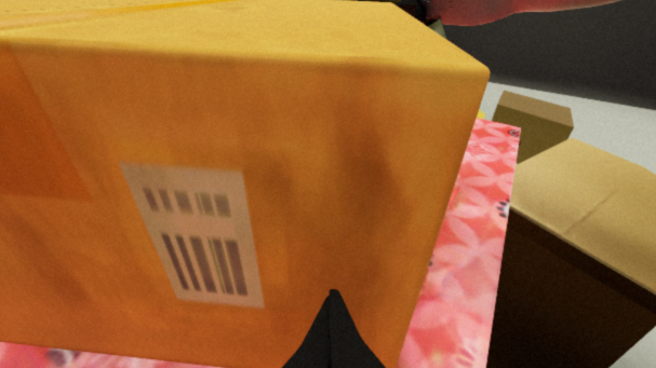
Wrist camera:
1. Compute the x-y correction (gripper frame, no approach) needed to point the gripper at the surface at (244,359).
2.6 inches to the left; 4.6 inches down
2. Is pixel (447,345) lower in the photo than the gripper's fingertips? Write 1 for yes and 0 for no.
1
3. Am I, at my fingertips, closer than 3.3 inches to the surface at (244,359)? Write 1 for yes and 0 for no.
0
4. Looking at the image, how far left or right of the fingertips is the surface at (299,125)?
0.5 inches to the left
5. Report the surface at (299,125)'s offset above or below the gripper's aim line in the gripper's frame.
2.5 inches up
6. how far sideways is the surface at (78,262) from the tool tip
5.7 inches to the left
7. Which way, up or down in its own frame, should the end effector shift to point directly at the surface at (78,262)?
down
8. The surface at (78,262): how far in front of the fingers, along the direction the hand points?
2.2 inches
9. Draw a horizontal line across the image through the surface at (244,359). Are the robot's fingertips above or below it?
above
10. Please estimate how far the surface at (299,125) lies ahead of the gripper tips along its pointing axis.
0.9 inches
